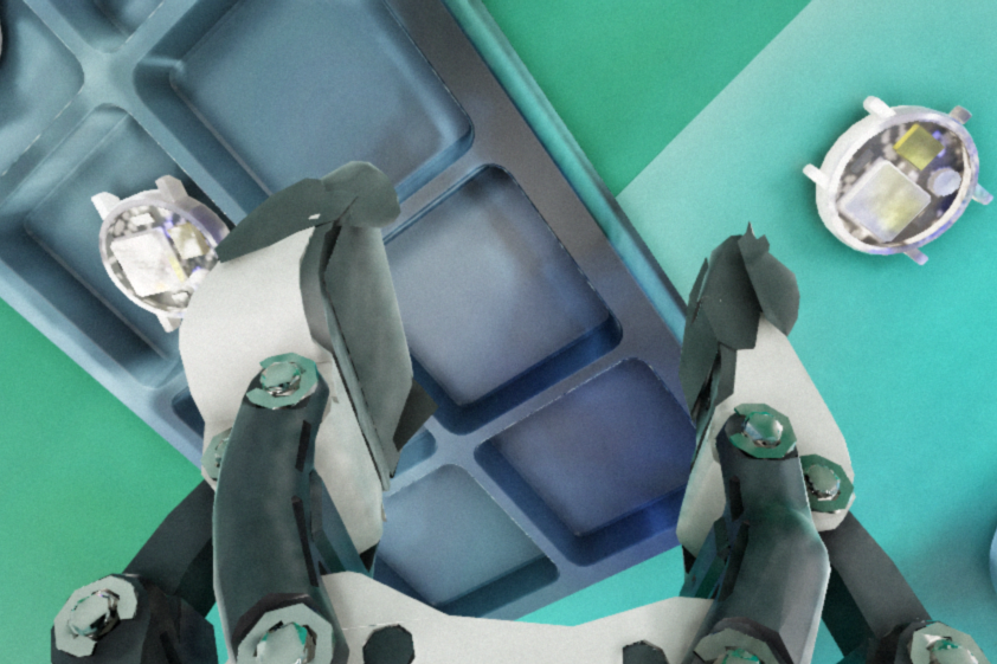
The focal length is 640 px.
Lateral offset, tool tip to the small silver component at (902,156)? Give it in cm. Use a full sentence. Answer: The left/right gap between the gripper fingers and the small silver component at (902,156) measures 8.7 centimetres right.
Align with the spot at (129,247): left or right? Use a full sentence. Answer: From the hand's current position, the spot at (129,247) is to the left.
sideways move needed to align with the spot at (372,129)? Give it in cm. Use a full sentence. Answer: To line the gripper up with the spot at (372,129), it needs to move 4.9 centimetres left.
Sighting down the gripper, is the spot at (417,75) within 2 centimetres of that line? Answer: no
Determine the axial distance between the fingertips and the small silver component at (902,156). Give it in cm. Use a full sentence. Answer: The remaining forward travel before the fingers are even with the small silver component at (902,156) is 4.5 centimetres.
